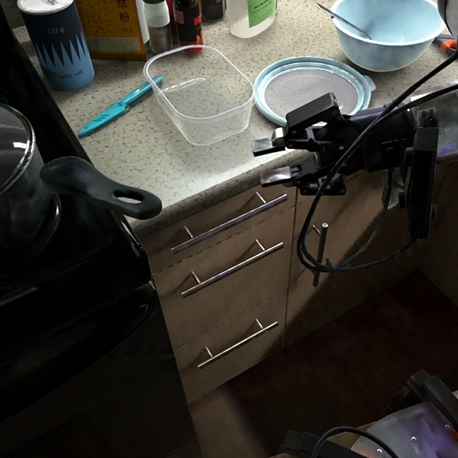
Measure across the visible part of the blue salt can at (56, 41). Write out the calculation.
Physical size ≈ 8.3 cm
Edges: (34, 48), (84, 34)
Apparent size = sqrt((84 - 34)^2 + (48 - 34)^2) = 52 px
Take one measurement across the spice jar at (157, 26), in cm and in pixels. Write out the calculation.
Physical size ≈ 4.1 cm
Edges: (147, 28), (170, 25)
Apparent size = sqrt((170 - 147)^2 + (28 - 25)^2) = 23 px
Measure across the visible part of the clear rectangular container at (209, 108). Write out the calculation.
Physical size ≈ 13.4 cm
Edges: (168, 116), (234, 66)
Apparent size = sqrt((234 - 168)^2 + (116 - 66)^2) = 83 px
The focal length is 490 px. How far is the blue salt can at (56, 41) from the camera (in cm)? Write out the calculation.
Distance = focal length * physical size / apparent size = 490 * 8.3 / 52 = 78.2 cm
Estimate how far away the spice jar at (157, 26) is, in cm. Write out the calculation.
Distance = focal length * physical size / apparent size = 490 * 4.1 / 23 = 87.3 cm
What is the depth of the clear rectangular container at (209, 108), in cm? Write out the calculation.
Distance = focal length * physical size / apparent size = 490 * 13.4 / 83 = 79.1 cm
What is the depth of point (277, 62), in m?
0.840
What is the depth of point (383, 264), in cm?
129.3
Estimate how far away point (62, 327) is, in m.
0.555
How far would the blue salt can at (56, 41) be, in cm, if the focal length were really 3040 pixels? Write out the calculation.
Distance = focal length * physical size / apparent size = 3040 * 8.3 / 52 = 485.2 cm
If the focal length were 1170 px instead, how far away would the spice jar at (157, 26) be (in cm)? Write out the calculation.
Distance = focal length * physical size / apparent size = 1170 * 4.1 / 23 = 208.6 cm
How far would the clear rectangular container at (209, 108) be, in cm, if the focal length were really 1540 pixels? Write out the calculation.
Distance = focal length * physical size / apparent size = 1540 * 13.4 / 83 = 248.6 cm
